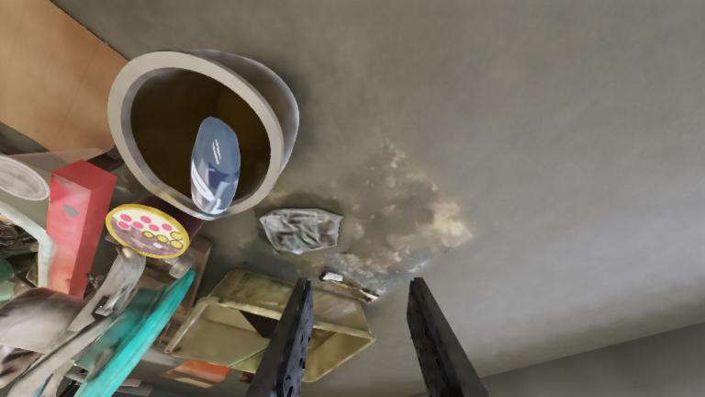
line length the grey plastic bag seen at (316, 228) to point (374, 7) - 555 mm
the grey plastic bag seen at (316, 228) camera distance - 682 mm
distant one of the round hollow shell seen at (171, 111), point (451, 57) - point (451, 57)
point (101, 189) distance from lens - 456 mm
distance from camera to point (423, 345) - 81 mm
